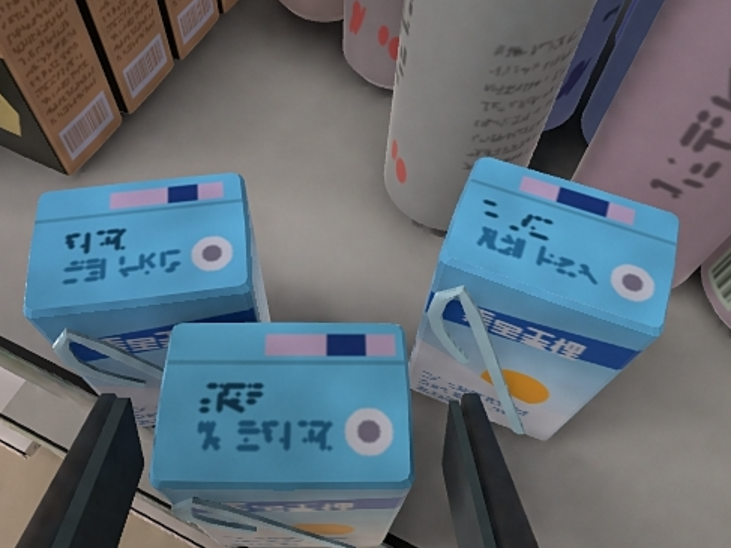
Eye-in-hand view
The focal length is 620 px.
<question>what's the real distance the spot at x=485, y=219 to the spot at x=111, y=63
No need to be exact. Reply in plain English.</question>
<answer>That's roughly 18 cm.</answer>
<question>What is the distance between the camera and the spot at x=18, y=155? No need to be exact. Reply in plain English.</question>
<answer>The depth is 26 cm.</answer>
<question>camera distance: the spot at x=272, y=469 less than the spot at x=140, y=410?</question>
<answer>yes</answer>
<question>Is the spot at x=170, y=230 farther from the camera than the spot at x=59, y=108, or is it the other way around? Reply in plain English.</question>
<answer>That's the spot at x=59, y=108.</answer>
